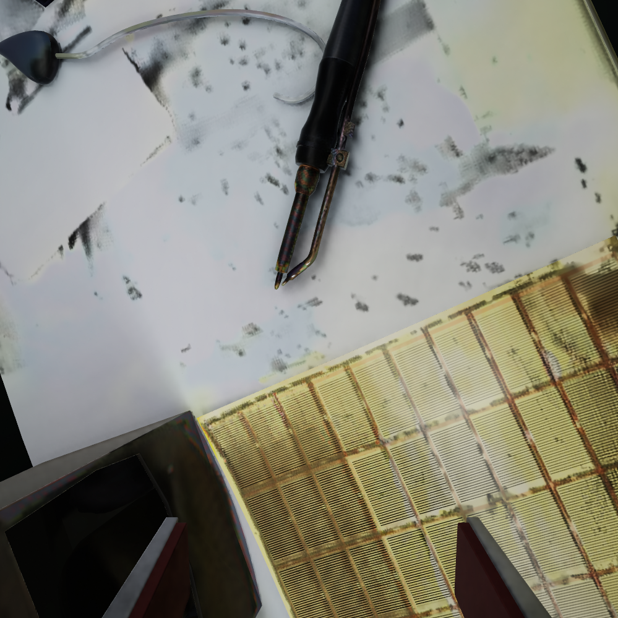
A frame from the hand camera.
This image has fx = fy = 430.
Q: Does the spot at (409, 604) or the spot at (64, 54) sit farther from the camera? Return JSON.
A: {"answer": "spot at (64, 54)"}
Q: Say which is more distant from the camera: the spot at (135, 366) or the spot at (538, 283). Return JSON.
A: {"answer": "spot at (135, 366)"}
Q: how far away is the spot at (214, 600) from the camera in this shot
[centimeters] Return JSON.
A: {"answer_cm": 23.8}
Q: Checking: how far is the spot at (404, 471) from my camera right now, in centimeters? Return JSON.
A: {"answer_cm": 24.6}
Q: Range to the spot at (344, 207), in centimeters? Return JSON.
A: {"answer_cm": 24.9}
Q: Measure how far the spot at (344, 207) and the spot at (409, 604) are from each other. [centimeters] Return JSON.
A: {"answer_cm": 23.3}
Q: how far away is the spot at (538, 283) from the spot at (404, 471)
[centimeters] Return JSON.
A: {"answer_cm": 12.6}
